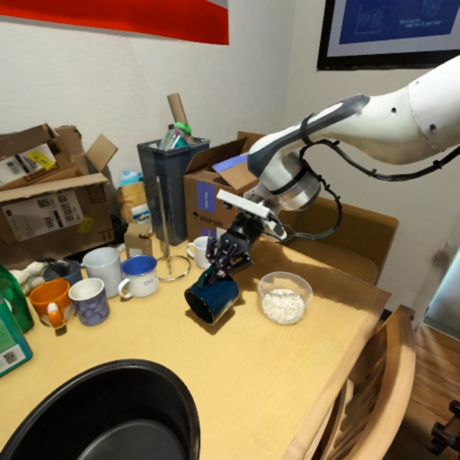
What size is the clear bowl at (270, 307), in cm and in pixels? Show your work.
Real size ≈ 14.2 cm
Edges: (285, 272), (285, 324)
Size in pixels = 324 - 272 = 52 px
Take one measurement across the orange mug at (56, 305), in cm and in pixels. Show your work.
Real size ≈ 11.5 cm
Edges: (45, 283), (65, 323)
Size in pixels = sqrt((65 - 45)^2 + (323 - 283)^2) = 45 px
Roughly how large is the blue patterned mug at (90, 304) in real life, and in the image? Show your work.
Real size ≈ 11.9 cm
Edges: (82, 279), (97, 324)
Size in pixels = sqrt((97 - 82)^2 + (324 - 279)^2) = 47 px
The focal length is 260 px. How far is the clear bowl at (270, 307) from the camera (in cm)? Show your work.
Depth = focal length * real size / size in pixels = 260 * 14.2 / 52 = 71.0 cm
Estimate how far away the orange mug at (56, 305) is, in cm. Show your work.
Depth = focal length * real size / size in pixels = 260 * 11.5 / 45 = 66.4 cm
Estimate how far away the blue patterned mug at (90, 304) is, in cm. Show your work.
Depth = focal length * real size / size in pixels = 260 * 11.9 / 47 = 65.8 cm
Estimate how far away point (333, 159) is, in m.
1.514
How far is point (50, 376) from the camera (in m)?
0.544
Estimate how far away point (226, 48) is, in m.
1.136
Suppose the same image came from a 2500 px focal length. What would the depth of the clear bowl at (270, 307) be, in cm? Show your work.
Depth = focal length * real size / size in pixels = 2500 * 14.2 / 52 = 682.7 cm
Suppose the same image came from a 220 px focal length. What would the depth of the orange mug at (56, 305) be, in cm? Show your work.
Depth = focal length * real size / size in pixels = 220 * 11.5 / 45 = 56.2 cm
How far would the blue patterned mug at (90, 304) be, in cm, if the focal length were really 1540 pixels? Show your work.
Depth = focal length * real size / size in pixels = 1540 * 11.9 / 47 = 389.9 cm
